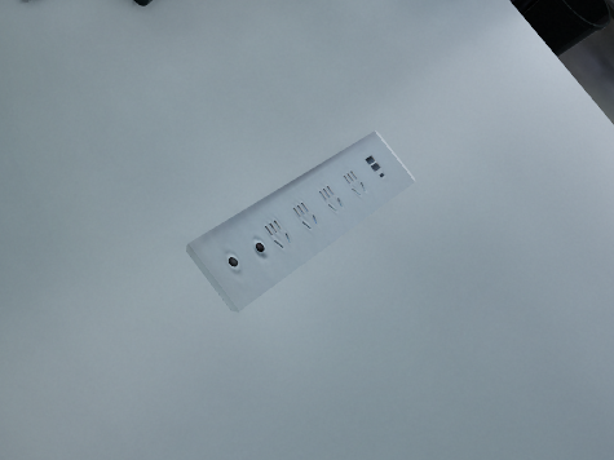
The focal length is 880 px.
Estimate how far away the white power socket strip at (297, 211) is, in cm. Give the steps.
True size: about 6.9 cm
Edge pixels: (280, 187), (324, 247)
Size in the image = sqrt((324 - 280)^2 + (247 - 187)^2) = 74 px
Distance = focal length * true size / size in the image = 880 * 6.9 / 74 = 82.1 cm
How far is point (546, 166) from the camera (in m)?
1.097
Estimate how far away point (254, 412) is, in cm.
66.7
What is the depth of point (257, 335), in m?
0.708
